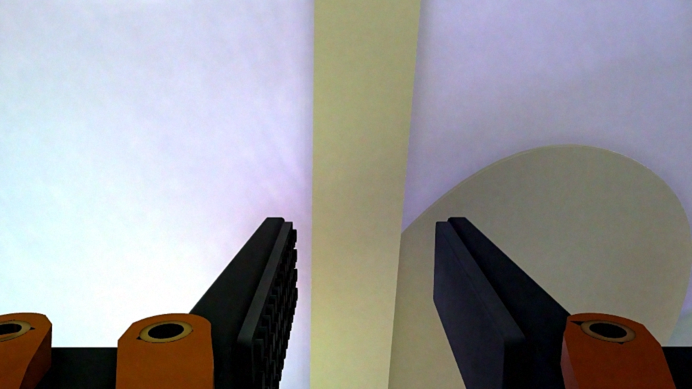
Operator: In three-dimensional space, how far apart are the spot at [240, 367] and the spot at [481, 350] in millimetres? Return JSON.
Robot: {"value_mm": 38}
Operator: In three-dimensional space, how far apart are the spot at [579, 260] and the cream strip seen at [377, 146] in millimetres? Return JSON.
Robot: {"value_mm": 69}
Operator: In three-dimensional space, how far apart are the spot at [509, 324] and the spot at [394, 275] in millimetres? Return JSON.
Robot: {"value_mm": 87}
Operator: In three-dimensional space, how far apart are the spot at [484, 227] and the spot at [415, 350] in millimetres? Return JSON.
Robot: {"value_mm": 48}
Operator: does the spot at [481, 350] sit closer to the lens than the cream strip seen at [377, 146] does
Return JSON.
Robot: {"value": true}
